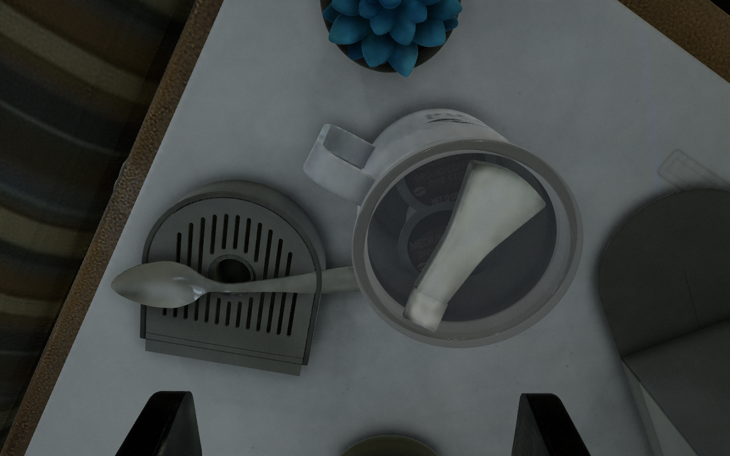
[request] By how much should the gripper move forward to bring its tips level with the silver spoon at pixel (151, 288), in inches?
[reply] 6.4in along the approach axis.
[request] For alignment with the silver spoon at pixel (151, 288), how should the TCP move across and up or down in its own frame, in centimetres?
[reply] Go 12.4cm left and 6.3cm down.
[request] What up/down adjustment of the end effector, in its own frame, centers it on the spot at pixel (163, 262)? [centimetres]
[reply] Move 4.4cm down.
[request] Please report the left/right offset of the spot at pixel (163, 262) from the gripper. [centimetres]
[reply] From here, 11.3cm left.
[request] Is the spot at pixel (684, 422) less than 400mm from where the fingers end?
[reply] Yes.
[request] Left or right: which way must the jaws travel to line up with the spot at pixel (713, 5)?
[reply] Right, as far as I can tell.
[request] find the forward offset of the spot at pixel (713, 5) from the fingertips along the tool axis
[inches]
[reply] That'd be 9.1in.
